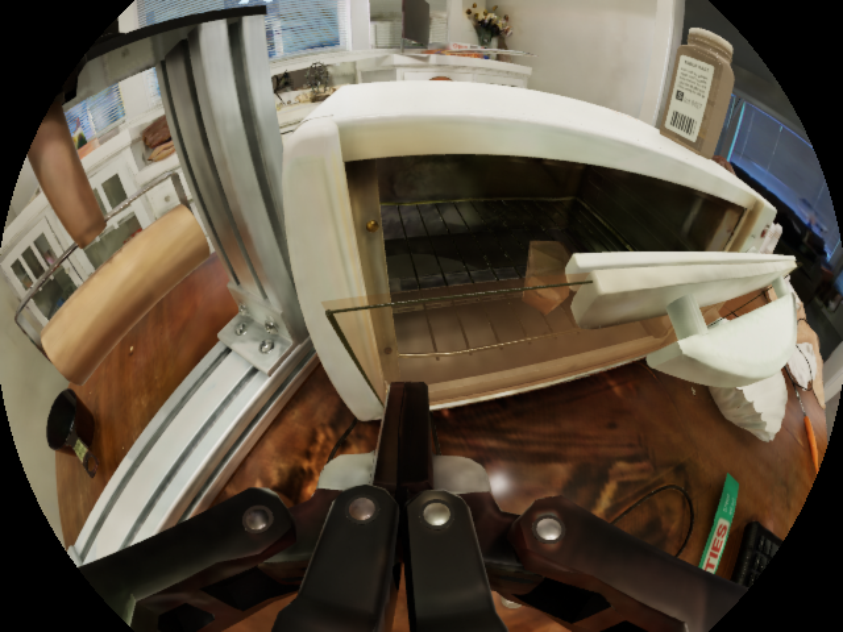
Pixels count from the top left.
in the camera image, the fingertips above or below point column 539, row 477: above
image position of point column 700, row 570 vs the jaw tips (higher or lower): lower
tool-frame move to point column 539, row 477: right by 91 mm / down by 121 mm / forward by 53 mm
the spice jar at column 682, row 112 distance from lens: 118 mm
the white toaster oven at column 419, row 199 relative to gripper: right by 1 mm / up by 61 mm / forward by 263 mm
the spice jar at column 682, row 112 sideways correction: right by 199 mm
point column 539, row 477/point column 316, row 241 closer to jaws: point column 316, row 241
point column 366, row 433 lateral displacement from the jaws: left by 38 mm
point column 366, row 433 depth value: 210 mm
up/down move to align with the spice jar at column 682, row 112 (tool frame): up by 155 mm
